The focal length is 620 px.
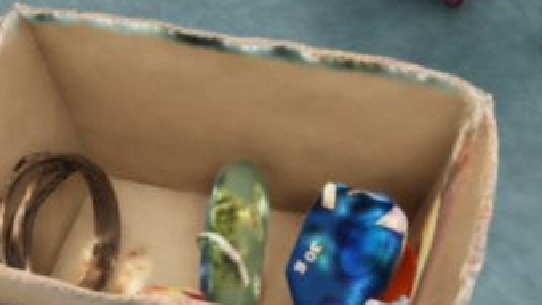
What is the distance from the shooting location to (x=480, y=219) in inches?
9.62

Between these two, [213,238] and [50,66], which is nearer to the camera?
[213,238]

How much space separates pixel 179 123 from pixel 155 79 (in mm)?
37

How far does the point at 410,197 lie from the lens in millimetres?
367

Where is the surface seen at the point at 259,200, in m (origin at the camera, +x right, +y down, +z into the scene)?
(-0.006, 0.027, 0.348)

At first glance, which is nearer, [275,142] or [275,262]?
[275,142]

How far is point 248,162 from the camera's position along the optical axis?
0.359m

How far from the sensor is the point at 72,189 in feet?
1.333

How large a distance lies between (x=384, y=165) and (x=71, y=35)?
180mm

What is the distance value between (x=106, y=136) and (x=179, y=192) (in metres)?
0.068

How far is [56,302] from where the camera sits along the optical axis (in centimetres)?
26.1

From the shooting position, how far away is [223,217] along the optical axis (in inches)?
13.20

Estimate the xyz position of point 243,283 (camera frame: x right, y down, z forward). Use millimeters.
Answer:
(-14, 66, 308)

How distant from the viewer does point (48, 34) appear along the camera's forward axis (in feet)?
1.059

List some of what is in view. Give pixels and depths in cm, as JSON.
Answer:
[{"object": "dark coiled cord", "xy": [99, 195], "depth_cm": 39.5}, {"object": "green oval toy", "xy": [247, 235], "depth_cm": 32.9}]

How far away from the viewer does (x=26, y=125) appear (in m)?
0.337

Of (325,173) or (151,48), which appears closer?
(151,48)
